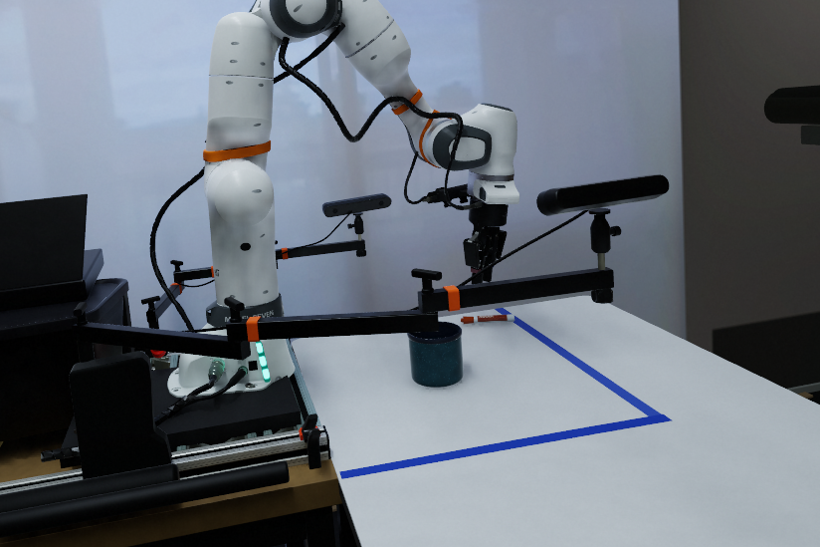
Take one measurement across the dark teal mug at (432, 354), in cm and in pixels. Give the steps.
Real size ≈ 9.5 cm
Edge pixels: (410, 355), (462, 353)
Size in pixels = √((462 - 410)² + (355 - 353)²) = 52 px
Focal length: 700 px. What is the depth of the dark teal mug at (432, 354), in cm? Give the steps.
Distance = focal length · real size / size in pixels = 700 · 9.5 / 52 = 127.9 cm
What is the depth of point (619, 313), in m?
1.581
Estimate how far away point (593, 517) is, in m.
0.859
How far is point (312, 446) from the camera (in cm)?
102.1
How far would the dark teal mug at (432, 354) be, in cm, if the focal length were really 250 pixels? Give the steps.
Distance = focal length · real size / size in pixels = 250 · 9.5 / 52 = 45.7 cm
